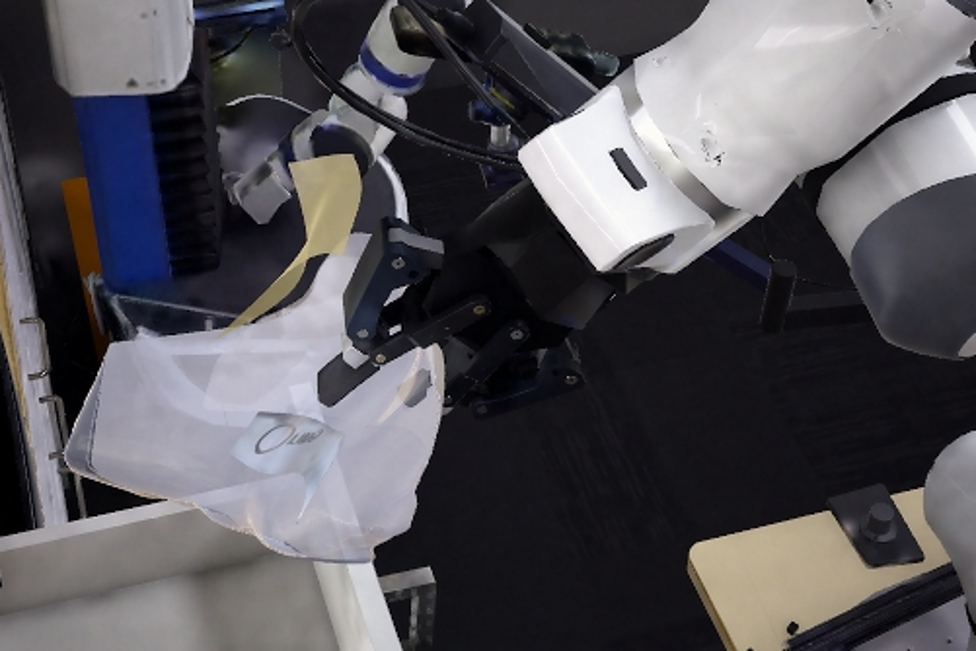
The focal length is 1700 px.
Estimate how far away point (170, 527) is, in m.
1.132
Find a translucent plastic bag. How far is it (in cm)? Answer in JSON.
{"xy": [149, 437], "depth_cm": 89.1}
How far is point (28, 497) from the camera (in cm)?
130.3
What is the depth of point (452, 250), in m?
0.791
